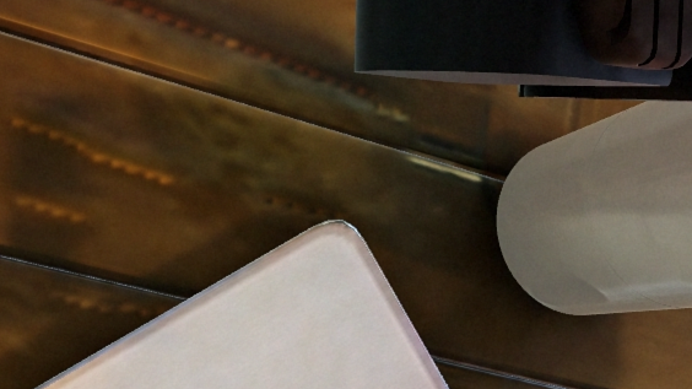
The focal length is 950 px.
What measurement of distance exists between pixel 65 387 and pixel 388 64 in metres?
0.172

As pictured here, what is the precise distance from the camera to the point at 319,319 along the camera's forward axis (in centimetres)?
21.8

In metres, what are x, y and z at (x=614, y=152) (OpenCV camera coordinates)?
(0.058, -0.009, 0.202)

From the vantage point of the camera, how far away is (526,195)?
0.238 metres

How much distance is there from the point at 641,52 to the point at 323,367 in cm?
17.5

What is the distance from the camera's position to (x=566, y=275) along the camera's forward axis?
0.228 m

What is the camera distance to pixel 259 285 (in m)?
0.215

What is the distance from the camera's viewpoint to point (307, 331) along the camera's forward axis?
216 millimetres

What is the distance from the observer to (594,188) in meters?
0.207

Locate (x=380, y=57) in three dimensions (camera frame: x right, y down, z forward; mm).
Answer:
(2, -7, 46)

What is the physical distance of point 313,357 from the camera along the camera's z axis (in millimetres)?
216

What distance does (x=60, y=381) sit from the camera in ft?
0.656

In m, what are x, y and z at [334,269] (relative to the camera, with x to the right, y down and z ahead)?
(-0.003, 0.017, 0.220)

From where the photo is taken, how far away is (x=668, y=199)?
0.182 metres
